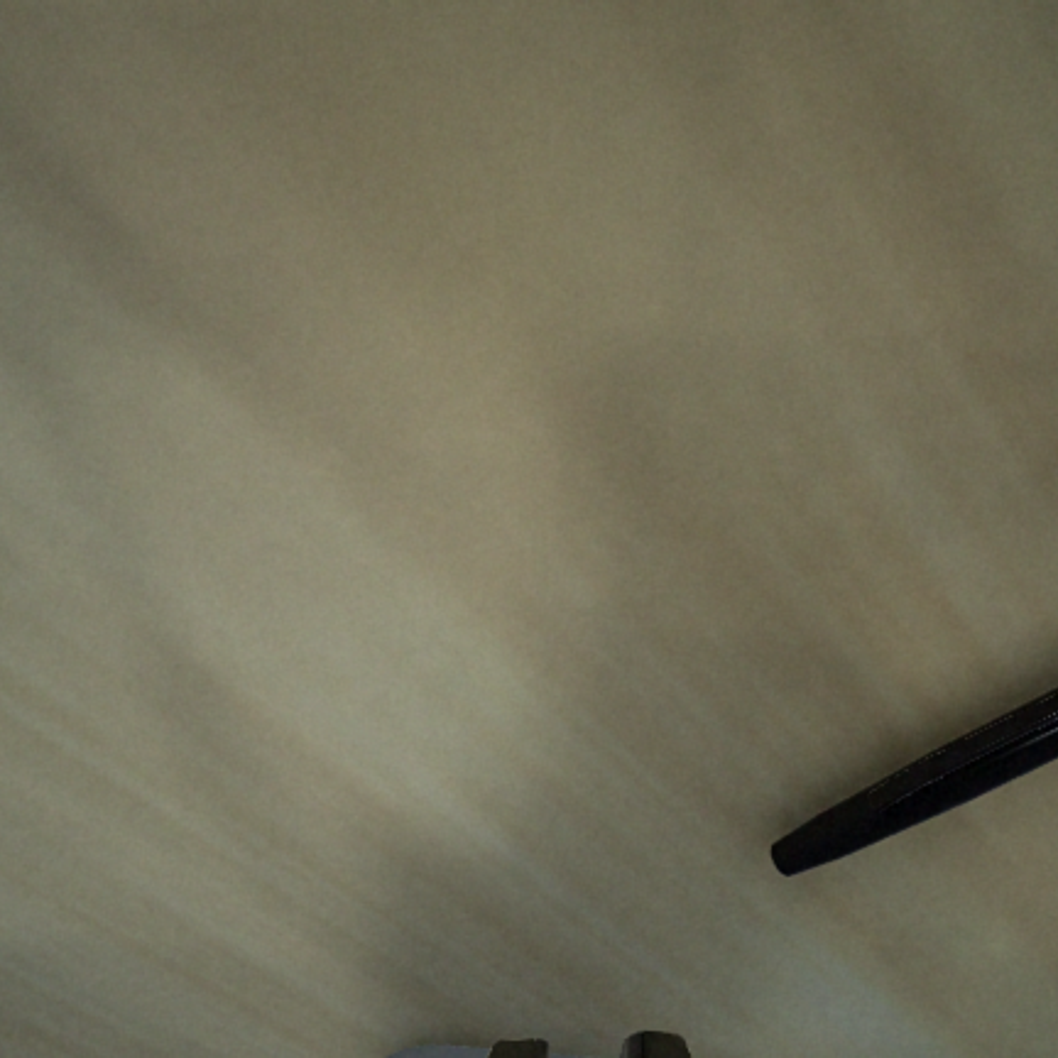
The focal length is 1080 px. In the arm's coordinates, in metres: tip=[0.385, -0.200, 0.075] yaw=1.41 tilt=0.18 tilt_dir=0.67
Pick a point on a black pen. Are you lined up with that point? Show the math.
Black pen: at (1012, 753)
Spot straight below the gripper: (523, 561)
Gap right in the picture ≈ 0.079 m
Gap up in the picture ≈ -0.040 m
Picture right, in the arm's axes = (cos(yaw), sin(yaw)) = (cos(1.41), sin(1.41)) = (0.160, 0.987)
Picture up, in the arm's axes = (-sin(yaw), cos(yaw)) = (-0.987, 0.160)
Move = gap right × picture right + gap up × picture up = 0.079 × (0.160, 0.987) + (-0.040) × (-0.987, 0.160) = (0.052, 0.072) m
New position = tip + move = (0.385, -0.200) + (0.052, 0.072) = (0.437, -0.128) m
Distance to move = √(0.052² + 0.072²) = 0.089 m
Lined up (within 0.02 m)? 0.089 ≥ 0.02, so no
